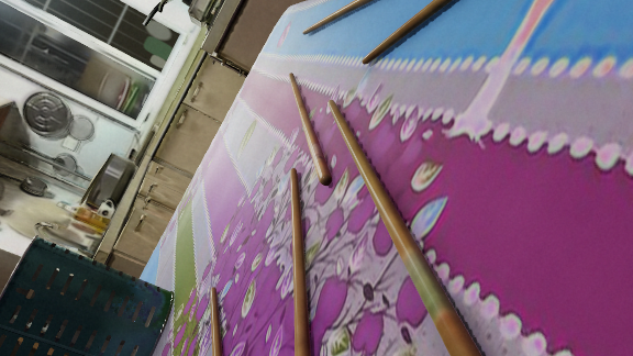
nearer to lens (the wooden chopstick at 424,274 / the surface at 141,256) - The wooden chopstick at 424,274.
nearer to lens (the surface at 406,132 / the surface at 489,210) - The surface at 489,210.
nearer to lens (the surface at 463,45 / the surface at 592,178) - The surface at 592,178.
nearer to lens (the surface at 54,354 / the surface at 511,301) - The surface at 511,301.
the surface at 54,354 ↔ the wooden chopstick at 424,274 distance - 406 mm.
